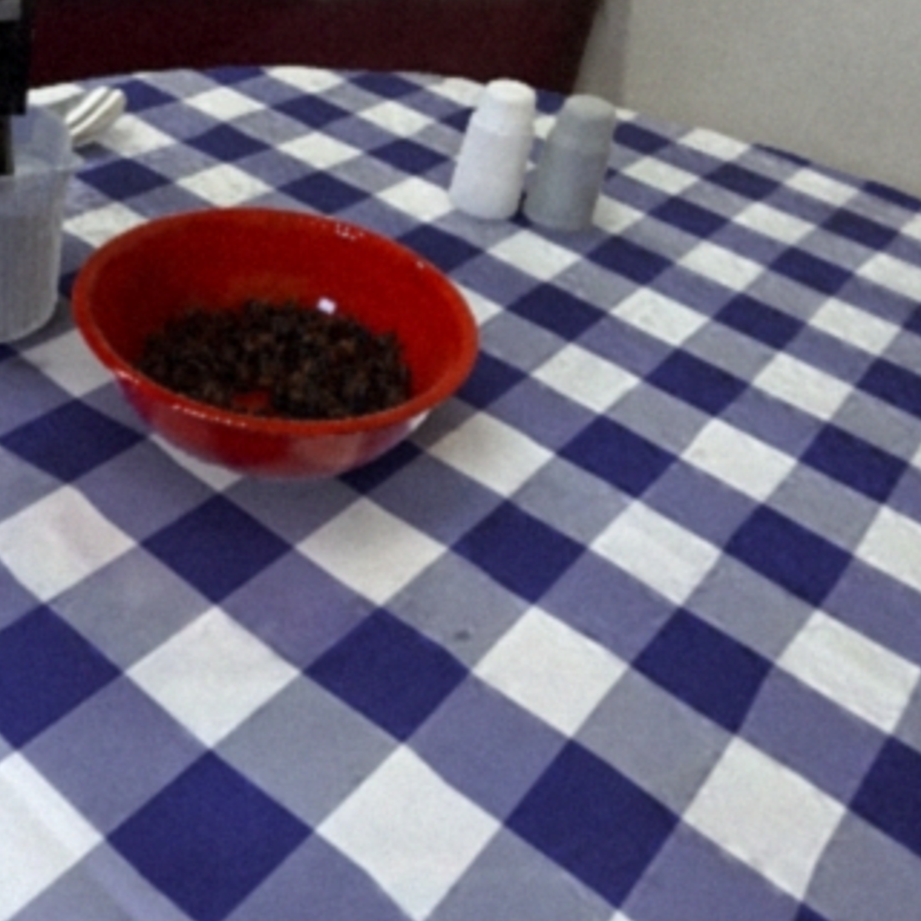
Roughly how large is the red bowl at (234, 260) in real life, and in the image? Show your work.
Physical size ~ 15.3 cm
Opposite edges: (87, 343), (477, 343)
Size in the image = 477 - 87 = 390 px
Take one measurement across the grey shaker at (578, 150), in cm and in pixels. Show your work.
Physical size ~ 7.6 cm
Opposite edges: (552, 229), (596, 98)
Size in the image = sqrt((596 - 552)**2 + (229 - 98)**2) = 138 px
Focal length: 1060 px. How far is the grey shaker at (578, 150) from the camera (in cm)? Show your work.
Depth = focal length * physical size / size in the image = 1060 * 7.6 / 138 = 58.4 cm
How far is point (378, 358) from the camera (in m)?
0.46
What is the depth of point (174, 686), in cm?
34.7
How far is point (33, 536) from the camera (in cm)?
38.9
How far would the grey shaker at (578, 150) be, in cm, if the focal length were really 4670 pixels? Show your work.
Depth = focal length * physical size / size in the image = 4670 * 7.6 / 138 = 257.2 cm
